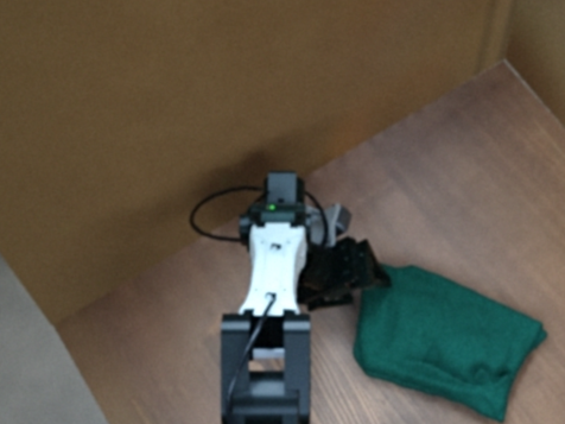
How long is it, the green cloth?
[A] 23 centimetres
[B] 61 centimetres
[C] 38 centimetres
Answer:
A
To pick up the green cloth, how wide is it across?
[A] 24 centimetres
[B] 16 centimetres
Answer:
B
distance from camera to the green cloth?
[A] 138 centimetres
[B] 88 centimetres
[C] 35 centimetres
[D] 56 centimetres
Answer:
A
